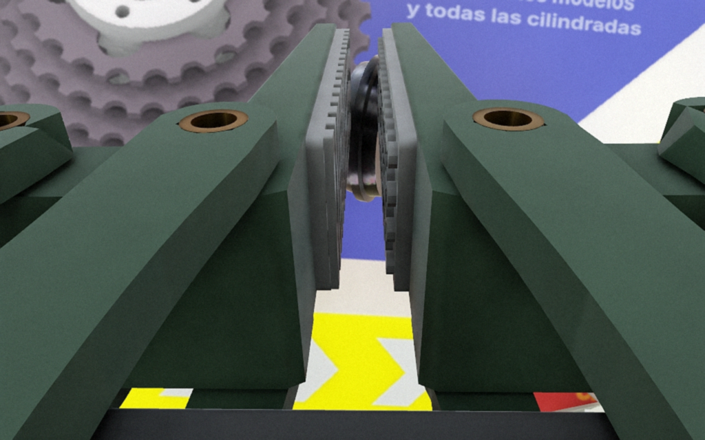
<question>How far does the surface at column 485, row 53 lie from the point of view of this shot?</question>
<answer>~20.7 centimeters</answer>
<question>How far does the surface at column 106, row 94 lie from the point of view of this shot?</question>
<answer>~20.1 centimeters</answer>
<question>How far does the surface at column 396, row 399 lie from the point of view of this shot?</question>
<answer>~22.0 centimeters</answer>
<question>How far does the surface at column 325, row 32 lie from the point of view of this shot?</question>
<answer>~10.2 centimeters</answer>
<question>How far does the surface at column 216, row 38 lie from the point of view of this shot?</question>
<answer>~20.1 centimeters</answer>
<question>How far does the surface at column 23, row 93 lie from the point of view of this shot?</question>
<answer>~19.9 centimeters</answer>
<question>what depth is the surface at column 374, row 247 at</question>
<answer>~21.3 centimeters</answer>
